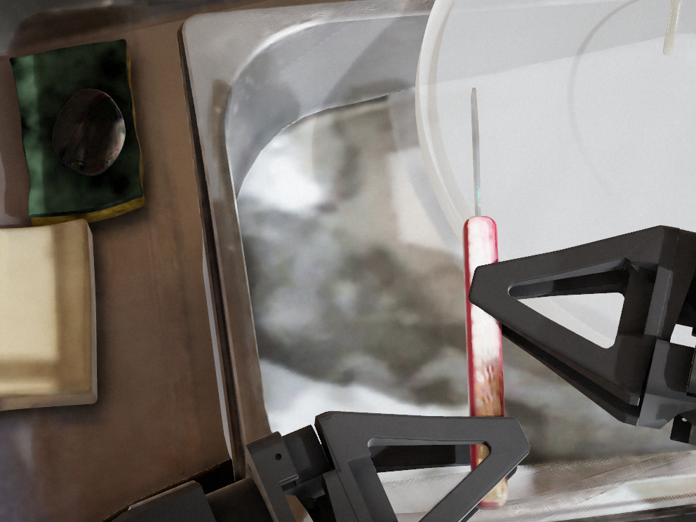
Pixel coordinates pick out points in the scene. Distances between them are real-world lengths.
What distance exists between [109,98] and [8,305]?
0.127 m

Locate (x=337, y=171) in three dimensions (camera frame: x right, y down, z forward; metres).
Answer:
(-0.006, -0.046, 0.995)

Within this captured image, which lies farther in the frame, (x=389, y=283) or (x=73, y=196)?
(x=73, y=196)

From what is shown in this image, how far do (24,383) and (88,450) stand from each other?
0.160 ft

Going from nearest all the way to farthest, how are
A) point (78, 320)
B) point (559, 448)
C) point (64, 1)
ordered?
point (559, 448) → point (78, 320) → point (64, 1)

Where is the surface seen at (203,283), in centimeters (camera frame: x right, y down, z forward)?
(-7.8, 1.2, 104.7)

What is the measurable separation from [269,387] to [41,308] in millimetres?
147

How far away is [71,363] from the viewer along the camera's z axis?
1.008 meters

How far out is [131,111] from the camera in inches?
41.88

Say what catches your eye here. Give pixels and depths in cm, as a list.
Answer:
- dark oval disc (83, 143): 104.0 cm
- red handled utensil (480, 373): 75.2 cm

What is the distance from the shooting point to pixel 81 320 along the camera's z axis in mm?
1016

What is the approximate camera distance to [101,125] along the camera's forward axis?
104.3 centimetres

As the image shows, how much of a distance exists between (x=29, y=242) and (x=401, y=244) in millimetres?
204

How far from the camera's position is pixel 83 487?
1.007m

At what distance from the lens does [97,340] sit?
40.83 inches

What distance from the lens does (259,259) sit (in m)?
0.982

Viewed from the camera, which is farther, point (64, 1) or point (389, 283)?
point (64, 1)

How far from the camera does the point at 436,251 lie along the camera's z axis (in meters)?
0.980
